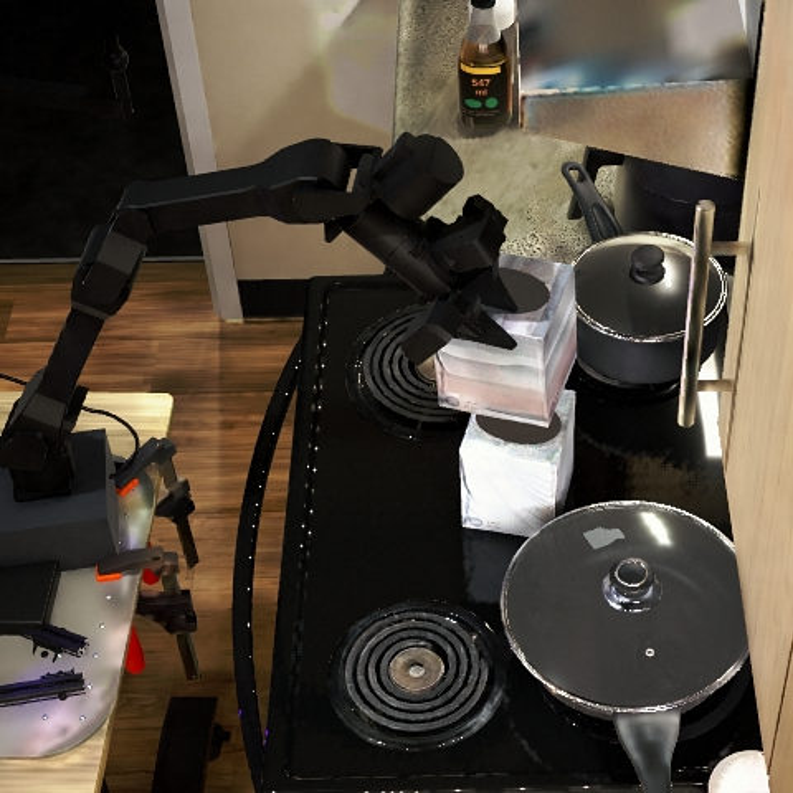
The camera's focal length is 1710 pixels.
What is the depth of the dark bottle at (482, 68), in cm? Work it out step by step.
True size ≈ 7.5 cm
Edges: (458, 68), (510, 68)
Apparent size = 510 - 458 = 52 px
Distance = focal length × true size / apparent size = 1710 × 7.5 / 52 = 246.6 cm
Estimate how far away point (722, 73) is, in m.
1.089
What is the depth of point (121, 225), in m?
1.644
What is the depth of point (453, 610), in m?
1.835
